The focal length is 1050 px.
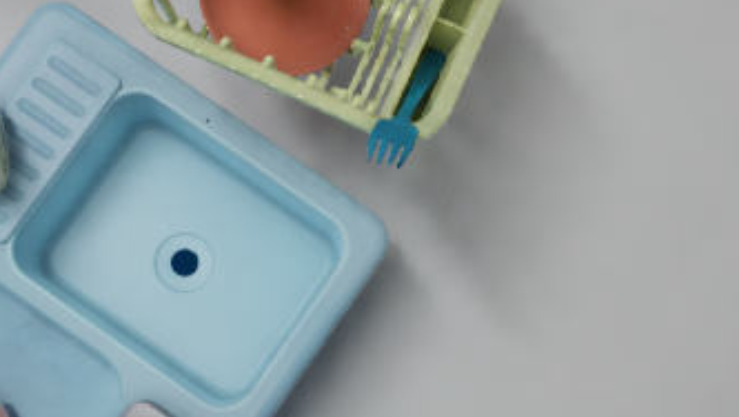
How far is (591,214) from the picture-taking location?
2.482 ft

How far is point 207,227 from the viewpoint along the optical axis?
0.698 meters

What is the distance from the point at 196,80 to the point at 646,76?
322 mm

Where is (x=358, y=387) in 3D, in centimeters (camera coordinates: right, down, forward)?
(-0.8, 12.4, 72.5)

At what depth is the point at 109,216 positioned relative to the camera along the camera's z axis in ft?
2.281

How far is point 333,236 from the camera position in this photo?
0.672 metres

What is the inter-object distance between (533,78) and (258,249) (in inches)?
9.33

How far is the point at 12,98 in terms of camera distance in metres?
0.645

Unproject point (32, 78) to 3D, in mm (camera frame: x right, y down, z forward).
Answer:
(-207, -79, 648)

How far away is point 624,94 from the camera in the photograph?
77.4 cm

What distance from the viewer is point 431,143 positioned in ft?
2.495

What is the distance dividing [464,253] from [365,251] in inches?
4.94

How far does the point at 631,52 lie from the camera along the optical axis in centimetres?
78.1

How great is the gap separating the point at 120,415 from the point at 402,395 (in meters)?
0.204
